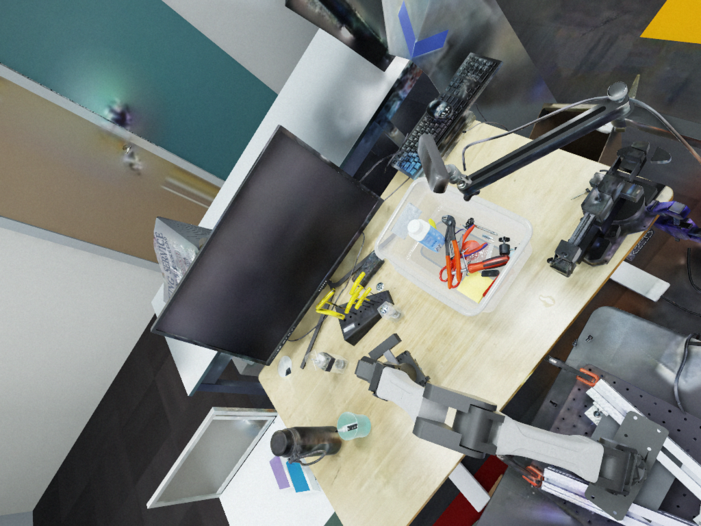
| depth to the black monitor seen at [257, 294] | 129 cm |
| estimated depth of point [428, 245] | 117 cm |
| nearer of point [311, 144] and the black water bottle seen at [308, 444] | the black water bottle seen at [308, 444] |
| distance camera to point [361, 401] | 124 cm |
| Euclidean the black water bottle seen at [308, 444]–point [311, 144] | 125 cm |
